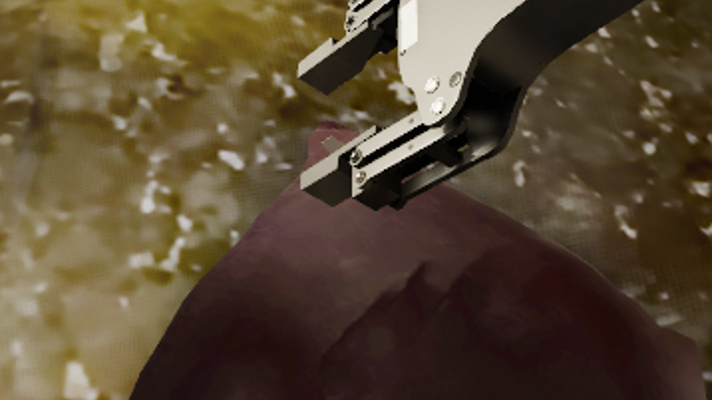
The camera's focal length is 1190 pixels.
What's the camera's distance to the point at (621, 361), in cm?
41.6 cm
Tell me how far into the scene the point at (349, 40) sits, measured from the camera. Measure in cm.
42.3 cm
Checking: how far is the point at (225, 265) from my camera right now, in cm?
43.1 cm
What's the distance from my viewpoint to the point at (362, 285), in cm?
42.3 cm
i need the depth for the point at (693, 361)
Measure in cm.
43.9 cm
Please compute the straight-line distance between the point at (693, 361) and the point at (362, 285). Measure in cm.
12.3 cm
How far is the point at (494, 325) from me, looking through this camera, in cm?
42.1 cm
